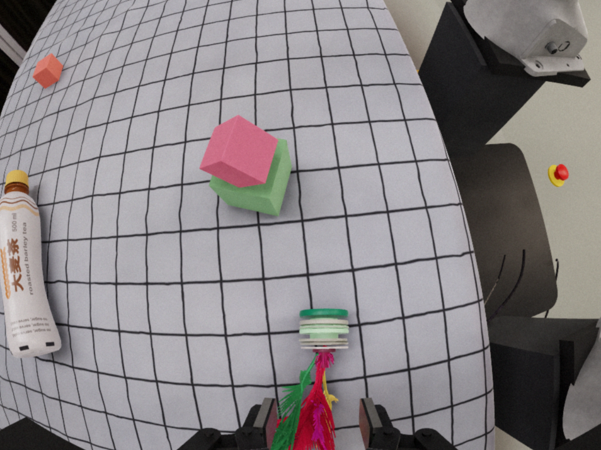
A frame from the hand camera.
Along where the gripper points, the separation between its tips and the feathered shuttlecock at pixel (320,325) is 0.05 m.
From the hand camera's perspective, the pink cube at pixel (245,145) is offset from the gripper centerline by 0.17 m up.
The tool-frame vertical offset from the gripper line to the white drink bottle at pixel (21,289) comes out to 0.05 m up.
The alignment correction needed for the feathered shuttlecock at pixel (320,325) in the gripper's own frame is 0.00 m to the right and 0.05 m up.
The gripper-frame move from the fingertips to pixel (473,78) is 0.21 m to the right, 0.33 m up and 0.16 m forward.
